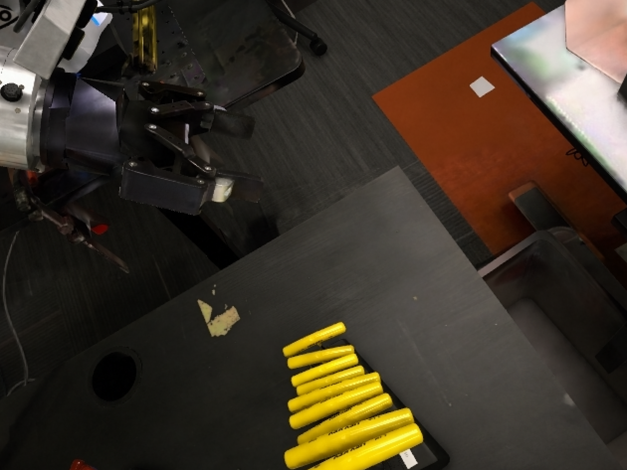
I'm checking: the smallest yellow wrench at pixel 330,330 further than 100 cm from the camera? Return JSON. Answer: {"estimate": false}
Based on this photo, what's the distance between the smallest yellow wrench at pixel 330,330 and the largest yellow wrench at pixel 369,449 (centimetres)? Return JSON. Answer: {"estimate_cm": 18.5}
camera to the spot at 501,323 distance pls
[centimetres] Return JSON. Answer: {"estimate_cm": 72.3}
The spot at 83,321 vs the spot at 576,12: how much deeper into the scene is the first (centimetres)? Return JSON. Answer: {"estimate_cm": 77.4}
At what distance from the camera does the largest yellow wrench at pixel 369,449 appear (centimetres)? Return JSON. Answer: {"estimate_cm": 49.9}
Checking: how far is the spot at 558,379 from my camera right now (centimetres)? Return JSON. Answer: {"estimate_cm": 136.2}
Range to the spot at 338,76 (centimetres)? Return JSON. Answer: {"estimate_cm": 191.6}
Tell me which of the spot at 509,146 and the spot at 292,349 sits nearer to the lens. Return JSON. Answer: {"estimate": "spot at 292,349"}
